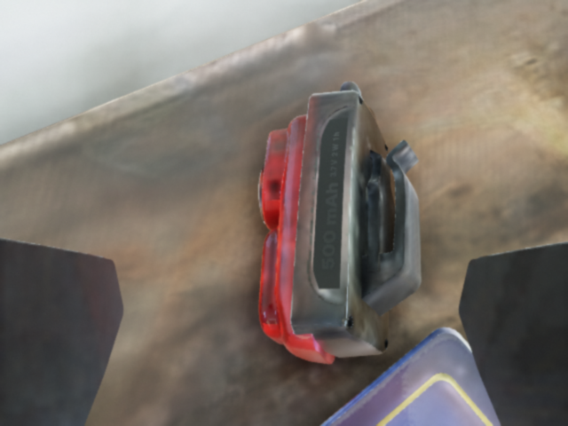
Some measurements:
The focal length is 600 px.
The distance from the camera to point x=50, y=44 is 15 cm.
The camera is separated from point x=106, y=82 by 18 cm.
Point x=65, y=39 appears at a camera distance of 15 cm.
The image puts point x=204, y=123 at a depth of 18 cm.
In terms of distance to the camera, between point x=61, y=143 and point x=366, y=139 the larger belongs to point x=61, y=143.
